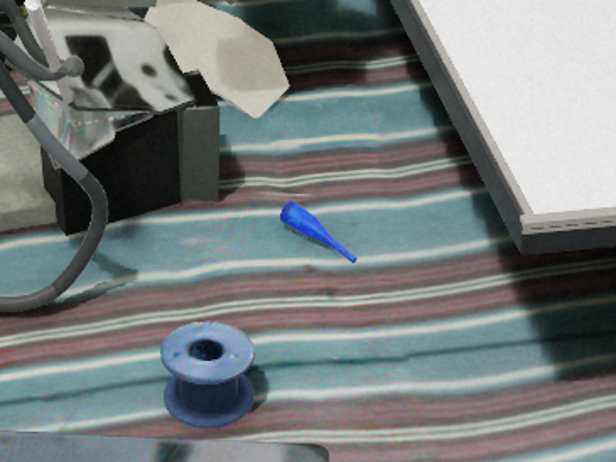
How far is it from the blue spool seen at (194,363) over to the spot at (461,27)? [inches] 6.2 inches.
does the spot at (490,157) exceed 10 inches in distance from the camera Yes.
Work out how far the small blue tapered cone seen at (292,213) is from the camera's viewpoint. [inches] 29.6 inches.
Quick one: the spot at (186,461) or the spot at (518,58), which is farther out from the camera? The spot at (518,58).
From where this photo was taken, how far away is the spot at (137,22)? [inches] 30.1 inches.
